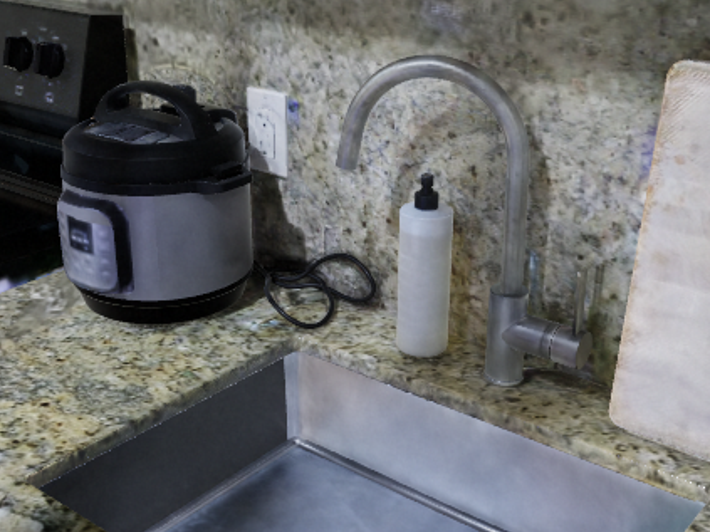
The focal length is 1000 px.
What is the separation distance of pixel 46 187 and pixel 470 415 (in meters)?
0.79

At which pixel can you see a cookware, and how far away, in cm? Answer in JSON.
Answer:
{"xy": [192, 136], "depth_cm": 119.8}

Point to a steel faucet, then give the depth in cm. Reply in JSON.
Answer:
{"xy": [504, 318], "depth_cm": 109.5}

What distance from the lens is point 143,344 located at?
3.973 feet

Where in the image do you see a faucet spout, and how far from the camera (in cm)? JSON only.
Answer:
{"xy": [390, 79], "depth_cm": 106.0}

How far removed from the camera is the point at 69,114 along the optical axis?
4.597ft

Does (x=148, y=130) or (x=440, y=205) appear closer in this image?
(x=440, y=205)

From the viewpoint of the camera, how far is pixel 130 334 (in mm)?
1236

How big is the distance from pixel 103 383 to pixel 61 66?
513mm

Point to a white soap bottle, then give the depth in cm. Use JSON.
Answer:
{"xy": [418, 274], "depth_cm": 114.2}

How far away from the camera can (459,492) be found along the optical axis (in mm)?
1143

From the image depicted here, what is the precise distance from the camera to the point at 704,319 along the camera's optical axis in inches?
37.69

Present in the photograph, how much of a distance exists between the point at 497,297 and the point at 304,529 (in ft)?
1.13

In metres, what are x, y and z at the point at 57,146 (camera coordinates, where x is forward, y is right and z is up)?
(1.481, -0.443, 0.178)

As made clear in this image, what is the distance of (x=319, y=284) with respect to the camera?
1.35 metres

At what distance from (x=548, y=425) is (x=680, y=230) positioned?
0.809ft

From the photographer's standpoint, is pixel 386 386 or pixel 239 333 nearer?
pixel 386 386

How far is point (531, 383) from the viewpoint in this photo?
3.706ft

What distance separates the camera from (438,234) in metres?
1.12

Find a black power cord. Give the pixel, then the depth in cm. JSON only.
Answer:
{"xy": [267, 274], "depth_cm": 135.0}

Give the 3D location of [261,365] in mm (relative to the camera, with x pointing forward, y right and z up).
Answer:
(1196, -113, -119)

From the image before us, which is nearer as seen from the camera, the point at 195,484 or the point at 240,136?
the point at 195,484
